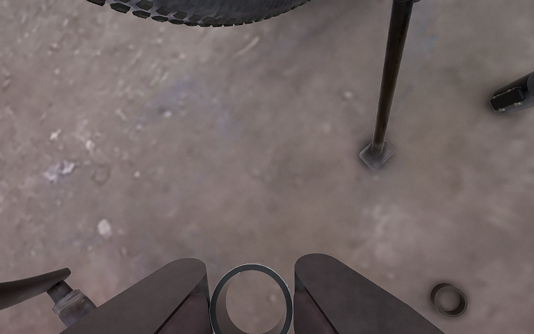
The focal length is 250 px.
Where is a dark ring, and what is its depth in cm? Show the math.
Position in the image: (462, 305)
Endpoints: (440, 313), (457, 287)
Span in pixels = √((457 − 440)² + (313 − 287)²) = 31 px
True span ≈ 3.4 cm
Distance from the camera = focal length × true span ÷ span in pixels = 250 × 3.4 ÷ 31 = 27.4 cm
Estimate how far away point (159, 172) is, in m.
0.335
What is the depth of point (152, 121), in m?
0.343
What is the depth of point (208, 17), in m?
0.182
